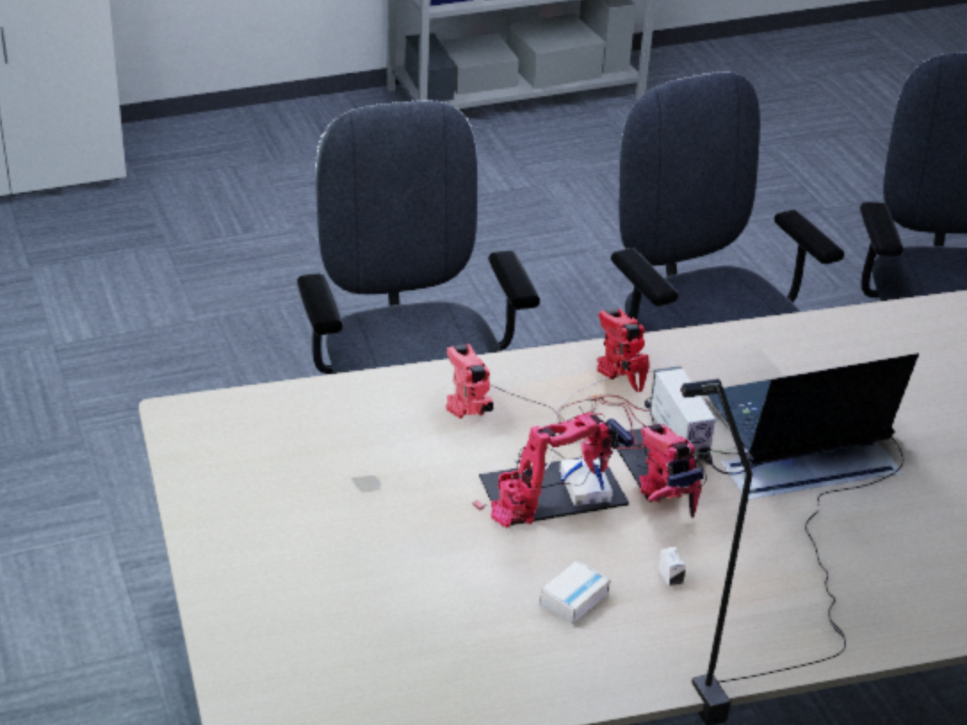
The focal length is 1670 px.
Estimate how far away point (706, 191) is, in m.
5.103
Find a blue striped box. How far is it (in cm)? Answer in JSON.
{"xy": [572, 602], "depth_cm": 369.8}
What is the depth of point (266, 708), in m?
3.501
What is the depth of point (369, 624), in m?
3.697
